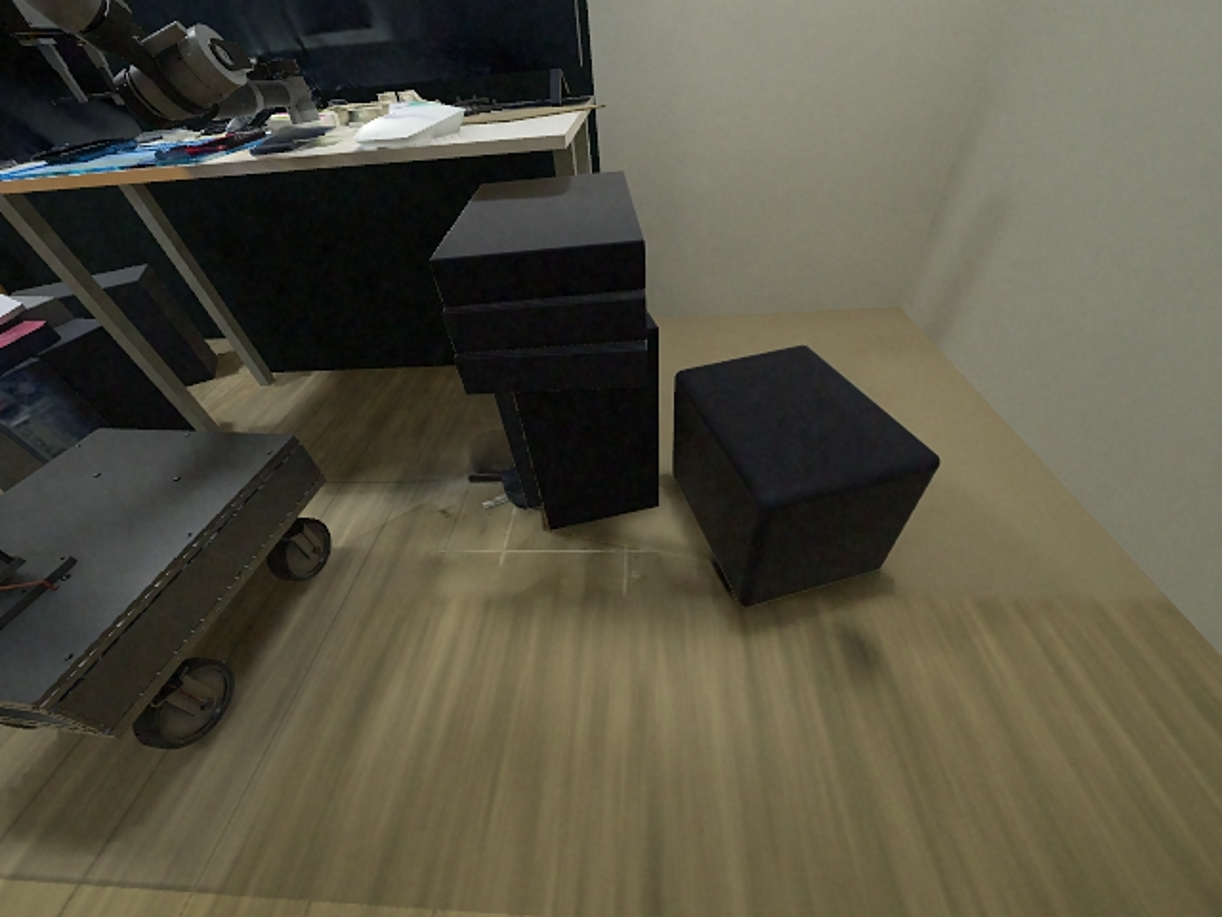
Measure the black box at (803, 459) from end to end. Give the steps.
Real size ≈ 53.5 cm
Endpoints: (773, 351), (838, 580)
Size in pixels = √((838 − 773)² + (580 − 351)²) = 238 px
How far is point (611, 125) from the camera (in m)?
1.571
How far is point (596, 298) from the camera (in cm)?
66.3
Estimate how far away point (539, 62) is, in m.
1.063
